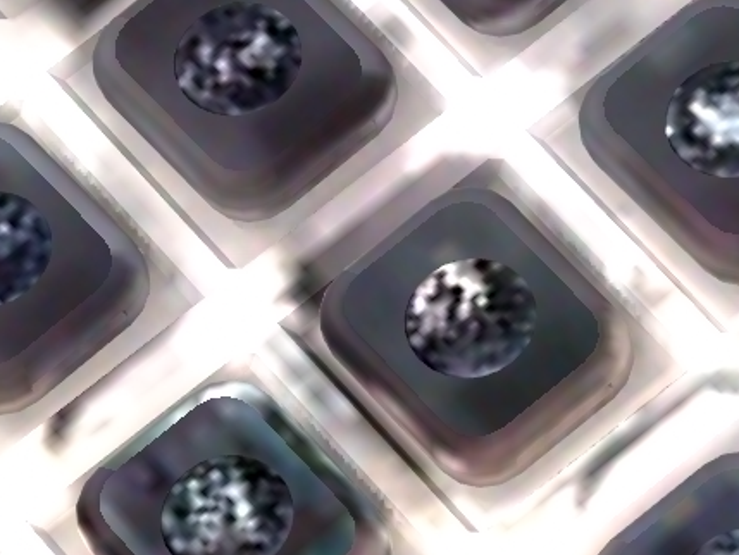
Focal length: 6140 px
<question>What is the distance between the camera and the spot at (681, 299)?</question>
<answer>around 1.060m</answer>
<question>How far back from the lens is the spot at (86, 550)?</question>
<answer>around 1.061m</answer>
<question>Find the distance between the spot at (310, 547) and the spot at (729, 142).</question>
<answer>around 0.102m</answer>
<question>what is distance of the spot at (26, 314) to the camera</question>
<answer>around 1.071m</answer>
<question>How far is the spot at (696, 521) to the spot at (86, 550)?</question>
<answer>around 0.108m</answer>
